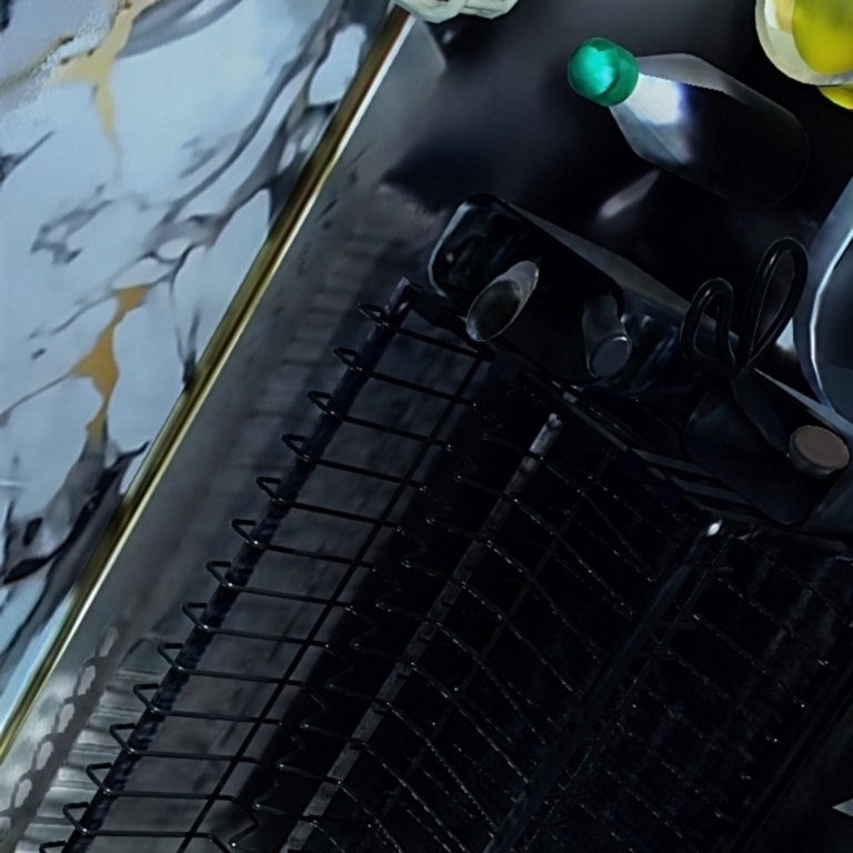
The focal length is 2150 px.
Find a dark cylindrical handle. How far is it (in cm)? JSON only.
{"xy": [601, 307], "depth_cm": 102.1}
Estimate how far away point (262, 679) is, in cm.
119.1
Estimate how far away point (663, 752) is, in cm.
130.2
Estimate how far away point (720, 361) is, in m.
1.04
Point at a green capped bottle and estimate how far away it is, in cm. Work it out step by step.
Location: (718, 119)
Endpoints: (685, 179), (739, 81)
Apparent size = sqrt((739 - 685)**2 + (179 - 81)**2) = 112 px
True size ~ 6.4 cm
Depth = focal length * true size / apparent size = 2150 * 6.4 / 112 = 122.9 cm
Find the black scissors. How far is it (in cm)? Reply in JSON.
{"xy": [746, 357], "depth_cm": 105.3}
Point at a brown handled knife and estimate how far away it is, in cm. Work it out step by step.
Location: (805, 442)
Endpoints: (790, 439), (843, 466)
Apparent size = sqrt((843 - 790)**2 + (466 - 439)**2) = 59 px
True size ~ 2.7 cm
Depth = focal length * true size / apparent size = 2150 * 2.7 / 59 = 98.4 cm
